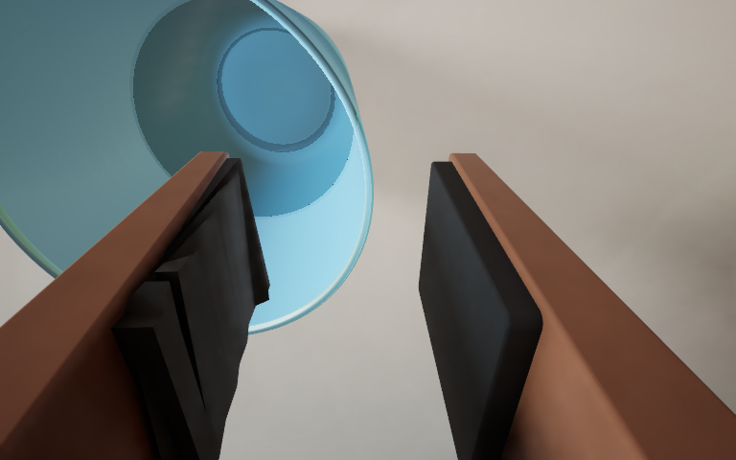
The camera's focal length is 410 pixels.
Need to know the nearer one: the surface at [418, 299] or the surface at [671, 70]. the surface at [671, 70]
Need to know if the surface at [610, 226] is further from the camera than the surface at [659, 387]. yes
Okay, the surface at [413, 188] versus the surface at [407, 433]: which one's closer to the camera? the surface at [413, 188]
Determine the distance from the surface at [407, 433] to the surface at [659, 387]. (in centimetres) 25.0 cm
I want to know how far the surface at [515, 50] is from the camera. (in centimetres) 13.7 cm
